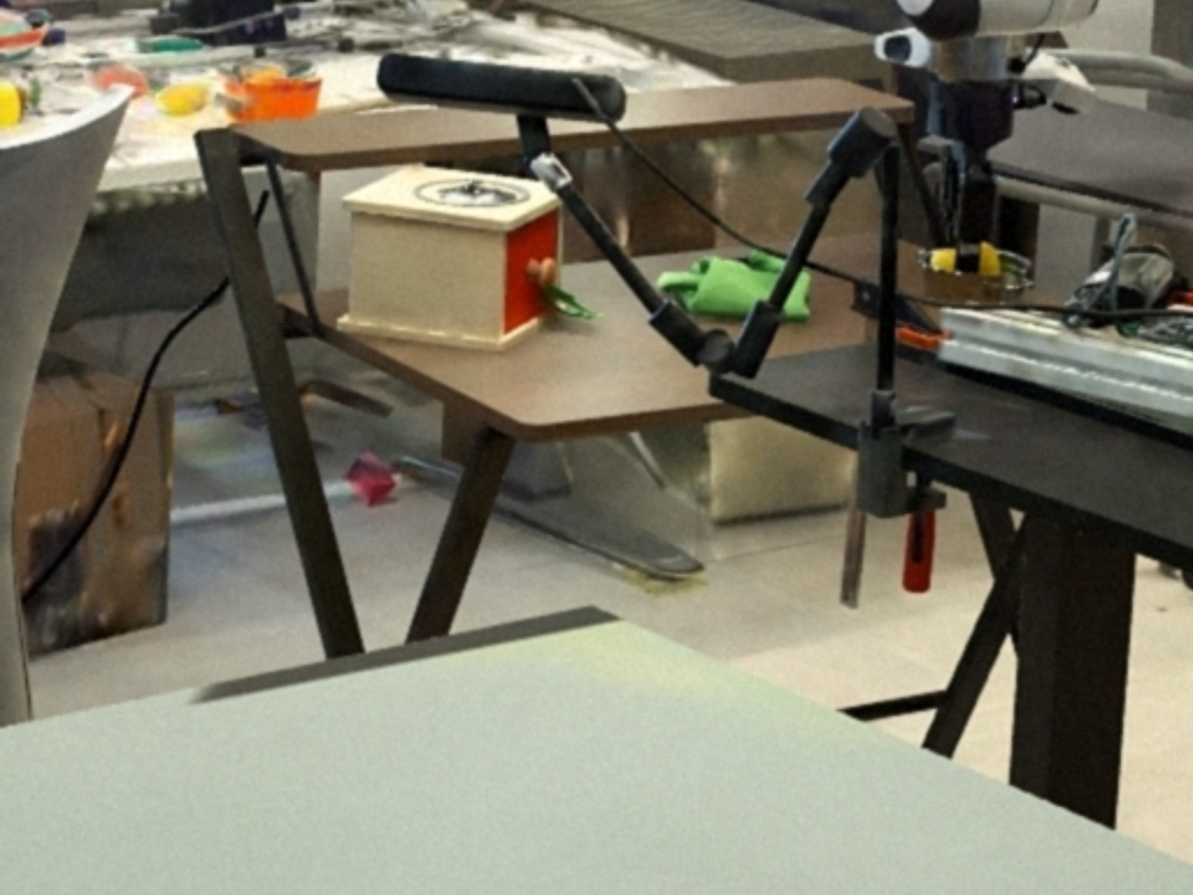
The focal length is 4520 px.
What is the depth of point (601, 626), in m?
2.929
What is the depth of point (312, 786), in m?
2.613
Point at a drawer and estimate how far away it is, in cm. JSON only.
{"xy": [524, 263], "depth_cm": 372.8}
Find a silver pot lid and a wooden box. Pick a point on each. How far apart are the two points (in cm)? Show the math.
Silver pot lid: pixel (494, 198), depth ≈ 372.9 cm
Wooden box: pixel (422, 289), depth ≈ 370.4 cm
Gap across the image ≈ 9.4 cm
Depth gap = 372.9 - 370.4 = 2.5 cm
Straight-line distance = √(gap across the image² + depth gap²) = √(9.4² + 2.5²) = 9.7 cm
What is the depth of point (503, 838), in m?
2.551
